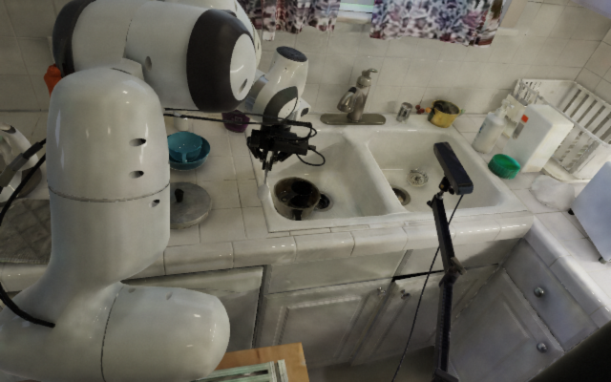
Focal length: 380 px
Looking at the teal cup seen at (190, 144) and the spot at pixel (487, 302), the camera sits closer to the teal cup seen at (190, 144).
Of the spot at pixel (538, 342) and the yellow container seen at (445, 116), the more distant from the viewpoint is the yellow container seen at (445, 116).
The distance between the camera and the white container seen at (530, 145) comes out to 1.32m.
In camera coordinates, the faucet seen at (360, 95) has a depth of 1.29m.
The range from the camera to the cabinet door seen at (347, 311) is 1.28m.
